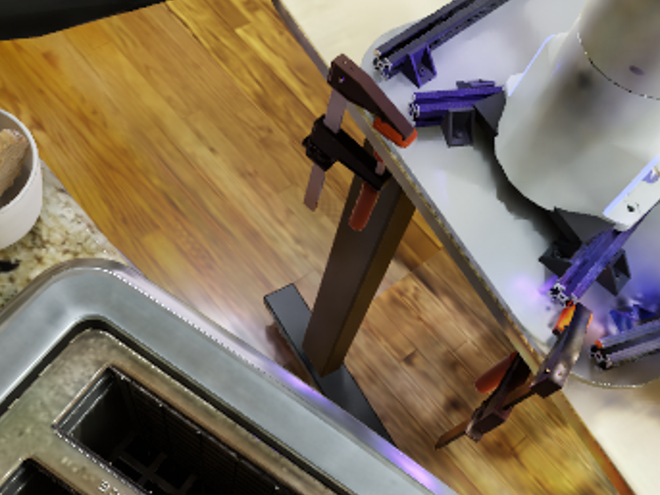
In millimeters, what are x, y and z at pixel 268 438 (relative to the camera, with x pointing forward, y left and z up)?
(320, 28, -90)

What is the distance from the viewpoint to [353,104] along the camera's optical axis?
73.1 cm

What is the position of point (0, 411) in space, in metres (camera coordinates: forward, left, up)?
(0.311, 0.147, -0.075)

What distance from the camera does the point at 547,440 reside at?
150.5cm

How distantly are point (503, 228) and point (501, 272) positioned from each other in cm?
4.8

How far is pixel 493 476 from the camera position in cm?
144.5

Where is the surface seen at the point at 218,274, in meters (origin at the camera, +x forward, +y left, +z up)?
(1.584, 0.246, -0.071)

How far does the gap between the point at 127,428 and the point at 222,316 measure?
109.1cm

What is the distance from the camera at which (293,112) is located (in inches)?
72.61

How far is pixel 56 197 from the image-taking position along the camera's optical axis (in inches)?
22.84

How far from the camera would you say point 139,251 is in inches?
62.31

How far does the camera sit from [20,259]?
1.799ft

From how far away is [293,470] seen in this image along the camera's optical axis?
317 mm

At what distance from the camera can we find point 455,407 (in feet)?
4.957
